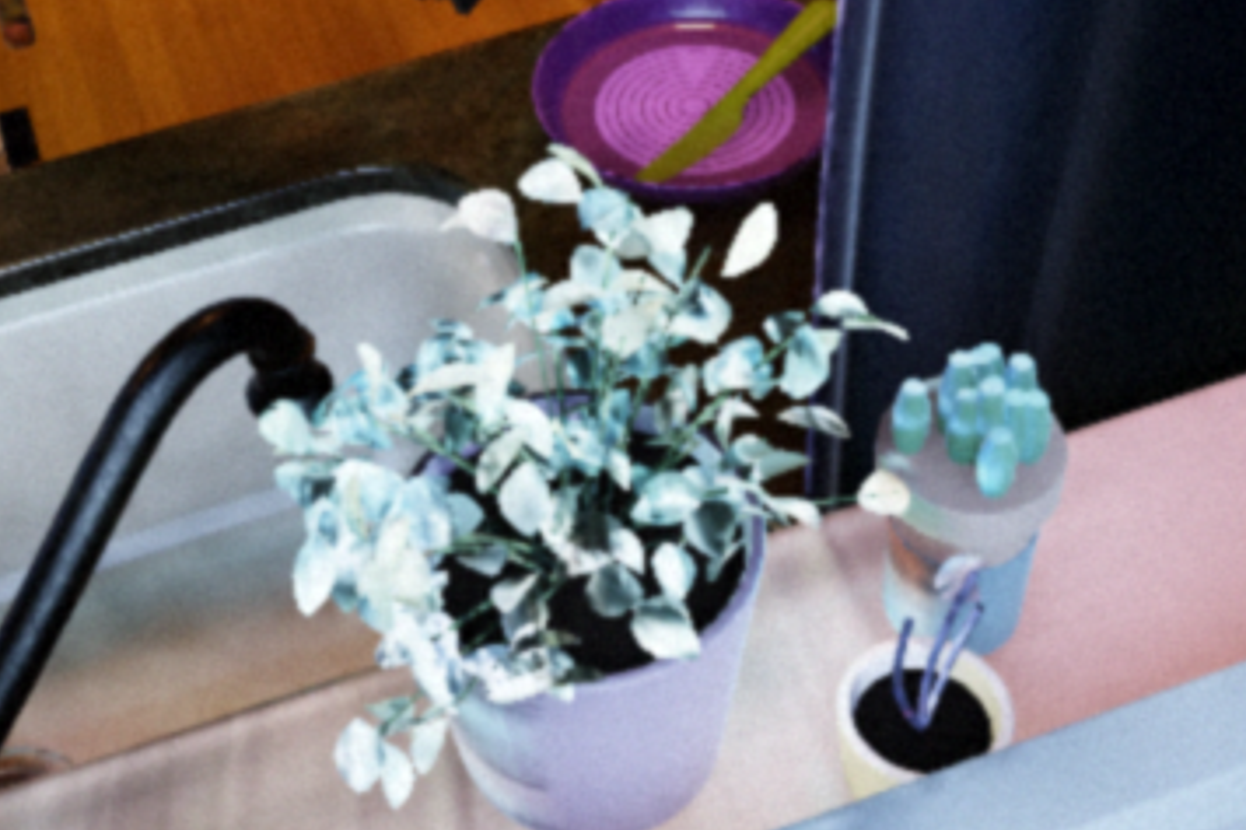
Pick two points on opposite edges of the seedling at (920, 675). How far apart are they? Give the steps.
True span ≈ 4.1 cm
Opposite edges: (837, 691), (986, 663)
Apparent span = sqrt((986 - 837)^2 + (691 - 663)^2) = 152 px
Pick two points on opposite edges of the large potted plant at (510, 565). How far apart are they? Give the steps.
True span ≈ 14.9 cm
Opposite edges: (343, 773), (725, 301)
Apparent span = sqrt((725 - 343)^2 + (773 - 301)^2) = 607 px
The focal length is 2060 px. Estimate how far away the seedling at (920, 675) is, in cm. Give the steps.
Depth = focal length * true span / apparent span = 2060 * 4.1 / 152 = 55.6 cm
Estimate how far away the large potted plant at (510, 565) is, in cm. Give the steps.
Depth = focal length * true span / apparent span = 2060 * 14.9 / 607 = 50.6 cm
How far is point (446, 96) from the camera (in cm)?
123.2
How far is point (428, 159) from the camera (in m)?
1.192
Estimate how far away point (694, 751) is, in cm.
54.0
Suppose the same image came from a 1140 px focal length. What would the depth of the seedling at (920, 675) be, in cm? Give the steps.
Depth = focal length * true span / apparent span = 1140 * 4.1 / 152 = 30.8 cm
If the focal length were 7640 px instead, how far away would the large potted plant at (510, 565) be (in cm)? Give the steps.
Depth = focal length * true span / apparent span = 7640 * 14.9 / 607 = 187.5 cm
